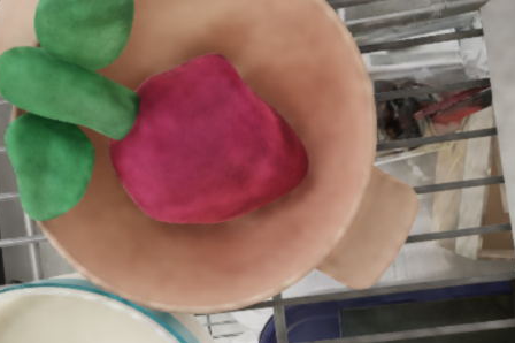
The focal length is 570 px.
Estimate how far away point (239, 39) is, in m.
0.223
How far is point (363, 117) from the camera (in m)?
0.186
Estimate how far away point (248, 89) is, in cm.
19.7
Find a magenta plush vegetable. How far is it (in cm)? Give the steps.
Pixel: (217, 127)
Endpoints: (22, 46), (224, 220)
Apparent size = √((224 - 22)² + (220 - 46)²) = 267 px
True size ≈ 8.8 cm
Depth = focal length · true size / apparent size = 570 · 8.8 / 267 = 18.8 cm
